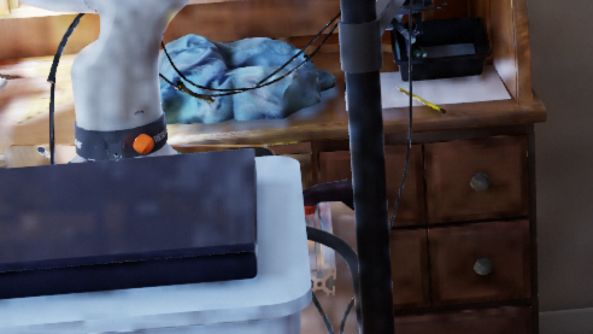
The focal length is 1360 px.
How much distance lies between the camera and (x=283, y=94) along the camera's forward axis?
2287mm

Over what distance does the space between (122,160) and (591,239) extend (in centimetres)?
181.0

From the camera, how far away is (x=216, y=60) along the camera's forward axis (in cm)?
231.9

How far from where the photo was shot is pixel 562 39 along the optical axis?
283.8 cm

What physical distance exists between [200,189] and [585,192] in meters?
1.812

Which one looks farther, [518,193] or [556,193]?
[556,193]

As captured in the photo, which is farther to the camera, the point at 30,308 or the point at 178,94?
the point at 178,94

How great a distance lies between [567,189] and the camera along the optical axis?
2.952 metres

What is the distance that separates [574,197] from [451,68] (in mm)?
673

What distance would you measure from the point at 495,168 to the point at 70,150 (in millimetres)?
707

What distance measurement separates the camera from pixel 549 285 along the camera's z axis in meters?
3.027

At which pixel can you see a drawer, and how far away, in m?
(467, 258), 2.339 m

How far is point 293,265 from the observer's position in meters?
1.191

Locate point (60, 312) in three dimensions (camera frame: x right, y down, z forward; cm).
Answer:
(-19.5, 12.1, 113.6)

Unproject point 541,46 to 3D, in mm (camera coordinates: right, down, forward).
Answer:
(513, -252, 2842)

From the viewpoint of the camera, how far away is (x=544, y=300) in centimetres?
304.0

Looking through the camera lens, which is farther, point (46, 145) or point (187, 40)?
point (187, 40)

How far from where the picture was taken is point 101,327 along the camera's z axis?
112.1 centimetres
